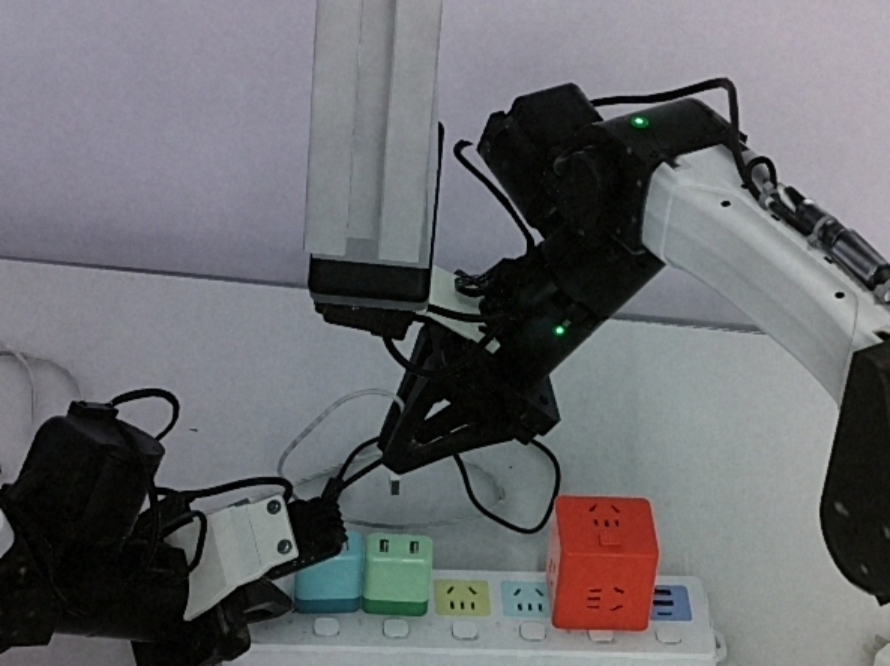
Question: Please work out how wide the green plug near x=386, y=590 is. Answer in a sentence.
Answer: The physical width of the green plug near x=386, y=590 comes out to 0.04 m.

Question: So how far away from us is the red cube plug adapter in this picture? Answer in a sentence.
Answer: The z-distance from the camera to the red cube plug adapter is 1.63 m.

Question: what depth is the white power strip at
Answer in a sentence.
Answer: From the viewpoint of this photo, the white power strip is 1.66 m away.

